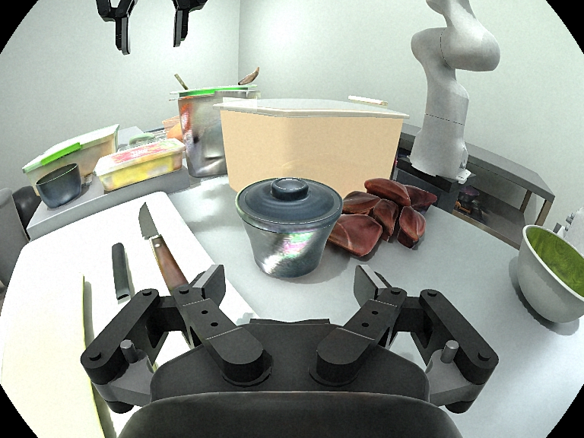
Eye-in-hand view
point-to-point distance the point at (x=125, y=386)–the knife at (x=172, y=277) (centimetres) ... 15.6
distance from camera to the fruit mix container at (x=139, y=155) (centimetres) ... 33.4
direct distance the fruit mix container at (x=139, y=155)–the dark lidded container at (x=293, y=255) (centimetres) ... 33.1
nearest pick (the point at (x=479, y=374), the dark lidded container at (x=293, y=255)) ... point at (x=479, y=374)
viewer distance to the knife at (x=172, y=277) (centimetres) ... 18.9
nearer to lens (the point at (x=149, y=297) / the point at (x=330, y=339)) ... point at (x=330, y=339)
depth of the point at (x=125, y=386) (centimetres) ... 4.4
